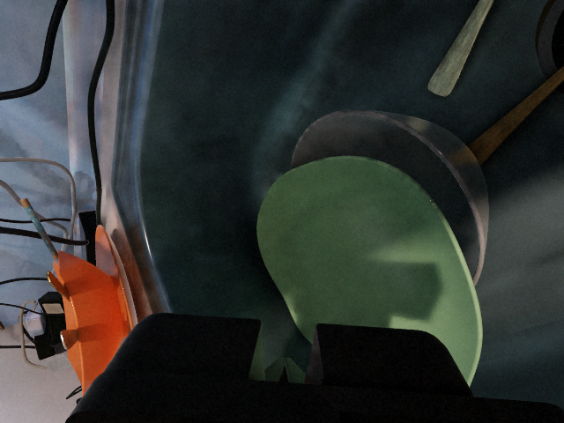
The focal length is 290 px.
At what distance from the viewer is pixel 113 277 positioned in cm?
42.5

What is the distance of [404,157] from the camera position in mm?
254

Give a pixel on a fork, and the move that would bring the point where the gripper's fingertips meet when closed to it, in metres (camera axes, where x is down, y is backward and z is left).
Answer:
(446, 86), offset (-0.175, -0.083, -0.128)

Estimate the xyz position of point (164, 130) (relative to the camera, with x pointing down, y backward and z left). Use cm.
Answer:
(-8.0, -29.1, 11.7)

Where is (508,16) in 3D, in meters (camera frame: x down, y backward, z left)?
(-0.133, -0.199, -0.155)

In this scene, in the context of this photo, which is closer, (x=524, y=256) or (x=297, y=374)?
(x=297, y=374)

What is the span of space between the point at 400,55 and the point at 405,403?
0.29 meters

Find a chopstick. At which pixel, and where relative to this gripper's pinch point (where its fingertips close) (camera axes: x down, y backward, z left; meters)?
(55,253), offset (-0.024, -0.221, 0.286)

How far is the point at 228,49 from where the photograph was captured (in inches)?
9.84

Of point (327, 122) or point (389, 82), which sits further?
point (389, 82)

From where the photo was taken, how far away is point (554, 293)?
20.2 cm

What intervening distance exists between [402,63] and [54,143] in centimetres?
44.6

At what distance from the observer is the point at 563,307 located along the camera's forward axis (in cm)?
19.8

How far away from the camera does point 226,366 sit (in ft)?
0.13

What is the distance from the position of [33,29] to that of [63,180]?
243 millimetres

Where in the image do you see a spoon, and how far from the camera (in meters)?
(531, 102), 0.190 meters

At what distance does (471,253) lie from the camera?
0.647 ft

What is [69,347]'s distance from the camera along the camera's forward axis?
0.969 feet

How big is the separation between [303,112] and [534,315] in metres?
0.28
